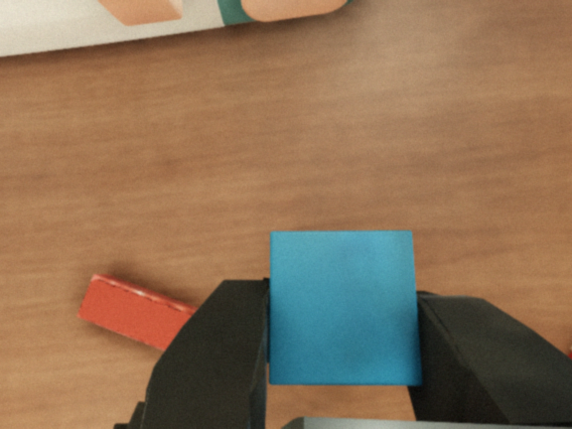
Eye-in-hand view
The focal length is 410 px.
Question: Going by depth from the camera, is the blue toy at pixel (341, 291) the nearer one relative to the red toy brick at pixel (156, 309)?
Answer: yes

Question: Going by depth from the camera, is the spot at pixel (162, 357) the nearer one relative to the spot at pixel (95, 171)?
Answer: yes

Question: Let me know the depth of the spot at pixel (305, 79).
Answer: 0.158 m

